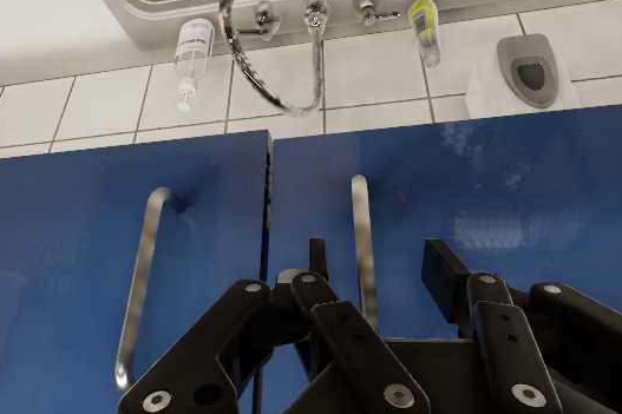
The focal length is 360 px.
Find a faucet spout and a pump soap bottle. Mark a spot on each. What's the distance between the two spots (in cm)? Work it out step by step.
Faucet spout: at (239, 52), depth ~ 48.6 cm
Pump soap bottle: at (196, 31), depth ~ 73.2 cm
Difference across the image ~ 21.1 cm
Depth difference = 73.2 - 48.6 = 24.6 cm
Straight-line distance = sqrt(difference across the image**2 + depth difference**2) = sqrt(21.1**2 + 24.6**2) = 32.4 cm
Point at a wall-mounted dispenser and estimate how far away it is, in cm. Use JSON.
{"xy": [536, 81], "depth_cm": 53.8}
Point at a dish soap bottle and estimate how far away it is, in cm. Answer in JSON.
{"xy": [418, 15], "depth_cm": 70.0}
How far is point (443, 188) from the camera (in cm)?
20.0
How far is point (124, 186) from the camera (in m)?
0.23
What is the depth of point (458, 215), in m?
0.19
